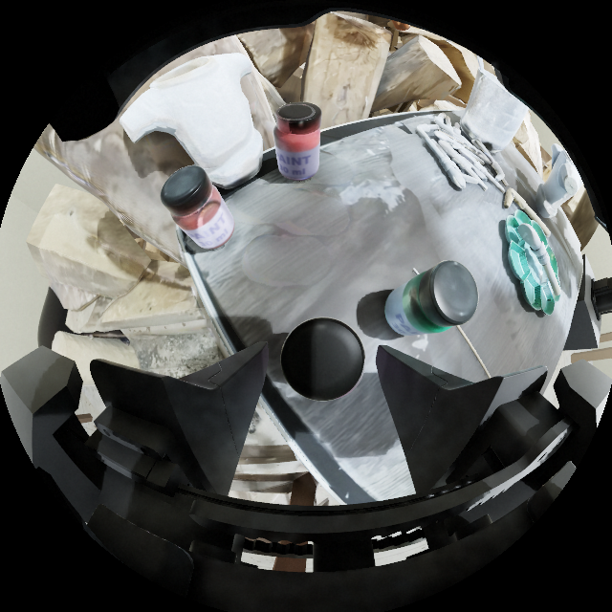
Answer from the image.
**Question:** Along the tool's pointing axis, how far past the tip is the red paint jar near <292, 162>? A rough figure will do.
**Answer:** Around 7 cm to go.

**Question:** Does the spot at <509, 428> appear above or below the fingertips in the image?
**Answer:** In the image, the spot at <509, 428> is below the fingertips.

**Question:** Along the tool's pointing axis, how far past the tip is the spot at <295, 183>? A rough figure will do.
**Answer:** Around 9 cm to go.

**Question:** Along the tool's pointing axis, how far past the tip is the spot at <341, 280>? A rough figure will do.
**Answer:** Around 5 cm to go.

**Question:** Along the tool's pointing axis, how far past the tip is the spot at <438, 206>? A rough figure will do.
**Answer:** Around 9 cm to go.

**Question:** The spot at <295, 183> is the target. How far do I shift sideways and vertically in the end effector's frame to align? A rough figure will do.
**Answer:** Move the gripper 2 cm left and 11 cm up.

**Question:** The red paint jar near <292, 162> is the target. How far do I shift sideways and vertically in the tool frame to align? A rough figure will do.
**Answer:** Move 2 cm left and 12 cm up.

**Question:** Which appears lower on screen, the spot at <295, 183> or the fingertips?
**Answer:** In the camera image, the fingertips appear lower than the spot at <295, 183>.

